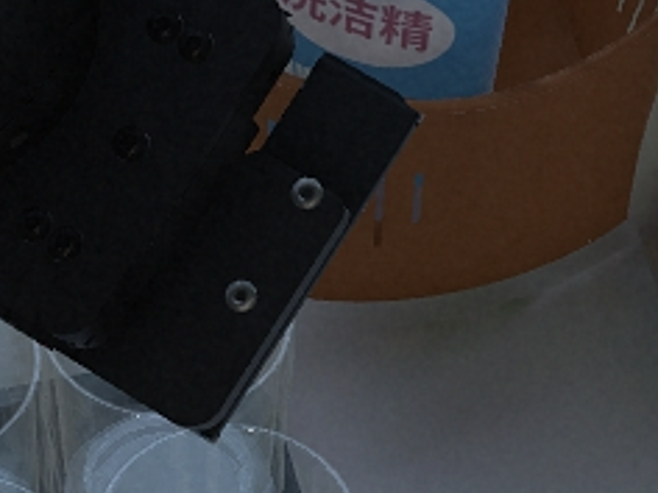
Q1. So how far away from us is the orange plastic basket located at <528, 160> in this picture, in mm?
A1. Estimated at 713 mm.

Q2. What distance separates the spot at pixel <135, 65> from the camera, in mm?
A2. 381 mm or so.

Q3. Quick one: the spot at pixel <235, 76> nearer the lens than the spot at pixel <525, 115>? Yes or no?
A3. Yes.

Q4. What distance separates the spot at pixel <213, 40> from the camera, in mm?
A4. Around 380 mm.

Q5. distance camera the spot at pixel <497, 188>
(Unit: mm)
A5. The depth is 718 mm.

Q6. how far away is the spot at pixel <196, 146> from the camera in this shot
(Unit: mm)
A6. Depth: 377 mm.

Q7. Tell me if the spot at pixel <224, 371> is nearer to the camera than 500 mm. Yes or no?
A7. Yes.

